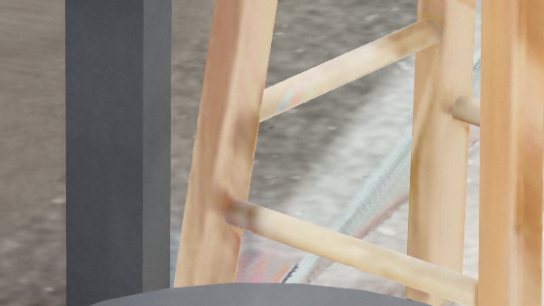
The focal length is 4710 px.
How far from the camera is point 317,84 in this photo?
317.6 centimetres

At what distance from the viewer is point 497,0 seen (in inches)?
115.93

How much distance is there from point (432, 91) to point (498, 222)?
0.329 m

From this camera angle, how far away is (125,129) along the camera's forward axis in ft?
8.288

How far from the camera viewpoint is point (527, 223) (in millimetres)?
2985

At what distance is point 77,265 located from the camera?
2.569 m

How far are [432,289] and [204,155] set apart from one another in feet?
0.631

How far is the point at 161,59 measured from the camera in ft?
8.321

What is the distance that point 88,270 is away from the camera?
2567 millimetres

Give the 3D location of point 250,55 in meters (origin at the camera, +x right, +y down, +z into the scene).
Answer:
(-0.014, -0.064, 3.090)

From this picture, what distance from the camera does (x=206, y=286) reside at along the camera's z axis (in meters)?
2.358

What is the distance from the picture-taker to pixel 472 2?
3.275 meters

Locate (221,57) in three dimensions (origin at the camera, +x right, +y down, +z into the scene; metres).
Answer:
(-0.034, -0.063, 3.097)

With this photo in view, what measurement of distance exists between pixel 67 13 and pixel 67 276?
155 mm

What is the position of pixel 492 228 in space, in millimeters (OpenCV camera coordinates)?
(140, 48, 2989)

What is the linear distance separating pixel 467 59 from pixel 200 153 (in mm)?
259
